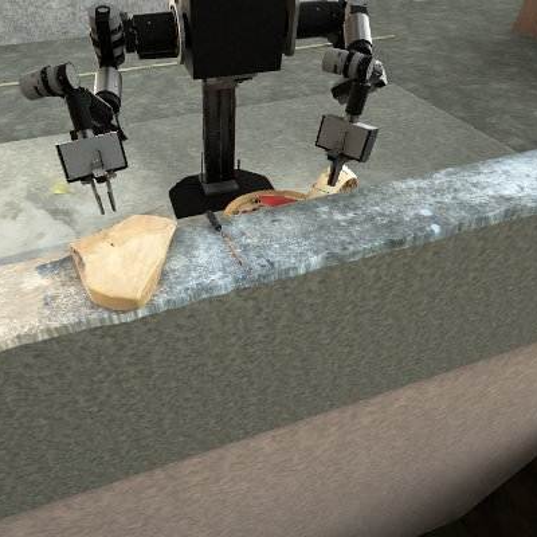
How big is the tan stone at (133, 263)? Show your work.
Physical size ≈ 22.5 cm
Edges: (83, 285), (170, 248)
Size in the image = √((170 − 83)² + (285 − 248)²) = 95 px
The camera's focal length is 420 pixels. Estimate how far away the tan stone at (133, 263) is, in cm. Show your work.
Depth = focal length × physical size ÷ size in the image = 420 × 22.5 ÷ 95 = 99.5 cm
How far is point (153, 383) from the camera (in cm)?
117.3
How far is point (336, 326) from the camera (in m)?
1.278
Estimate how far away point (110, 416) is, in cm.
121.8
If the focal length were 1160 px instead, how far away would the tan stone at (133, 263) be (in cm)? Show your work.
Depth = focal length × physical size ÷ size in the image = 1160 × 22.5 ÷ 95 = 274.7 cm
